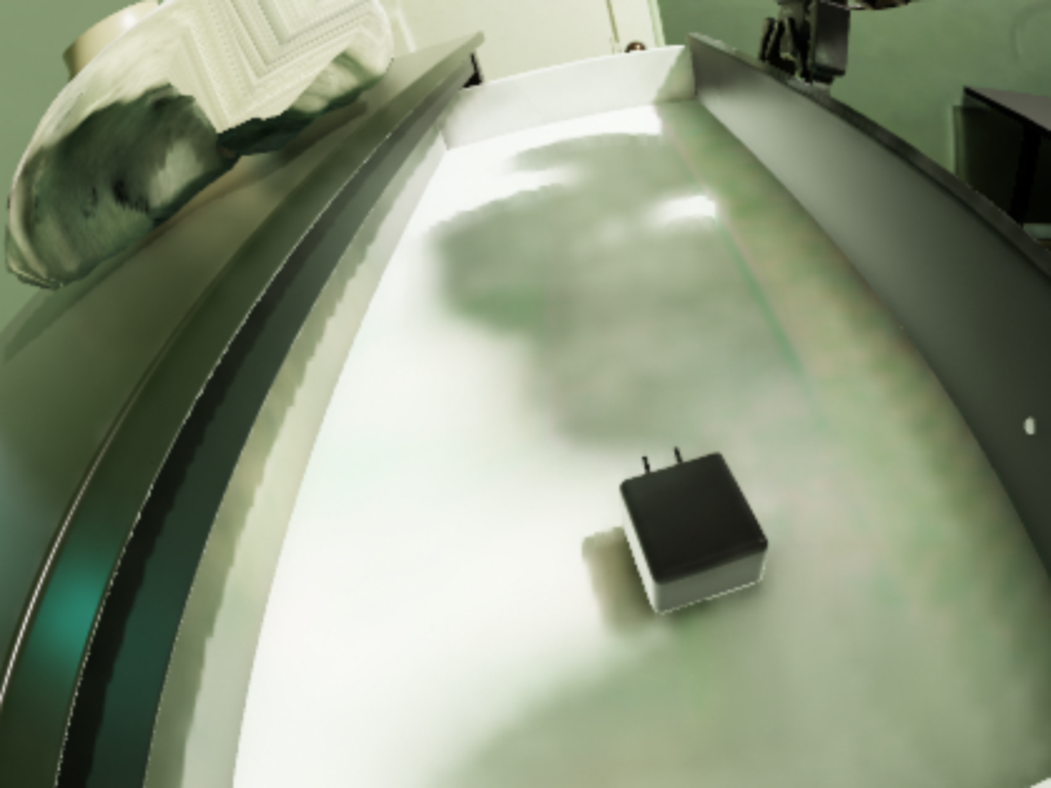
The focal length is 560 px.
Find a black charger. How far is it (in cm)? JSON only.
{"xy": [665, 528], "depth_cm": 17.7}
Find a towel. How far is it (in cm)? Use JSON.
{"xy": [114, 119], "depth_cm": 14.0}
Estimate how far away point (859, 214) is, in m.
0.267
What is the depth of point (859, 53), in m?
1.402
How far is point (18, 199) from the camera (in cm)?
13.7
